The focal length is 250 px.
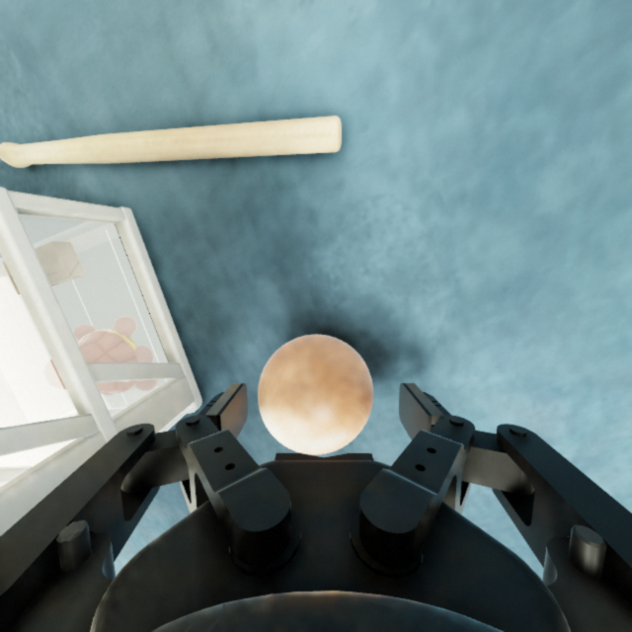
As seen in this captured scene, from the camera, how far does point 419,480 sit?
62 millimetres

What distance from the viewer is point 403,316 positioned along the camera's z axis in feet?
0.49

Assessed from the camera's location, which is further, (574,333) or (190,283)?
(190,283)

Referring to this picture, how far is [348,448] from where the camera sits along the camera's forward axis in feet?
0.60

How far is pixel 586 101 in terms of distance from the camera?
0.11 m

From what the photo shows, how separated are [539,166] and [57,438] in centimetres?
25.6

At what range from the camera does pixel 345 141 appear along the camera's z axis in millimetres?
135

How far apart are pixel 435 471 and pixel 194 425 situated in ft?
0.27

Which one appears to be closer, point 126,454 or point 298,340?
point 126,454

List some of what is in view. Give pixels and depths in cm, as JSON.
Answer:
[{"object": "orange ball", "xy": [322, 416], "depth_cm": 11.1}, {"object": "wooden drumstick", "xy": [62, 151], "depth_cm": 15.9}]

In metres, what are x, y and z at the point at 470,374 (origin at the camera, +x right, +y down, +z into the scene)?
(0.091, 0.035, 0.150)

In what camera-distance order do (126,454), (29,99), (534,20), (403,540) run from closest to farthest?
1. (403,540)
2. (126,454)
3. (534,20)
4. (29,99)

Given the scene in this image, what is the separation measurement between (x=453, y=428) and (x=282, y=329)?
0.11 m

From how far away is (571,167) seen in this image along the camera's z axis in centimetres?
11.6

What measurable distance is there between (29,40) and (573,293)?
0.35 metres

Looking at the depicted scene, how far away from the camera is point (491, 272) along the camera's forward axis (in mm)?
134

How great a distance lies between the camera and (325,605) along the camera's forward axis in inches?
0.89

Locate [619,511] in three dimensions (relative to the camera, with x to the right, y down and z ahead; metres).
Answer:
(0.070, 0.045, 0.059)
